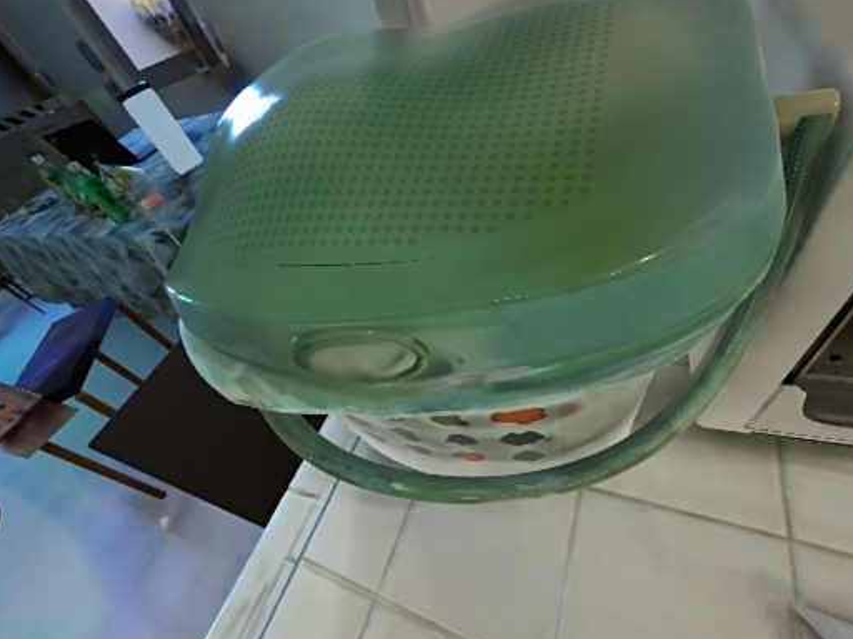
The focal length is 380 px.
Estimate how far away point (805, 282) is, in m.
0.146
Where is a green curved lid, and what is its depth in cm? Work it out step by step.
Location: (389, 192)
Opposite edges: (180, 248), (790, 248)
Span in the image = 790 - 180 = 610 px
Real span ≈ 21.2 cm
Distance from the camera = focal length * real span / span in the image = 380 * 21.2 / 610 = 13.2 cm
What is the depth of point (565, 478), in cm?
18.2
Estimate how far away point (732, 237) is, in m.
0.097
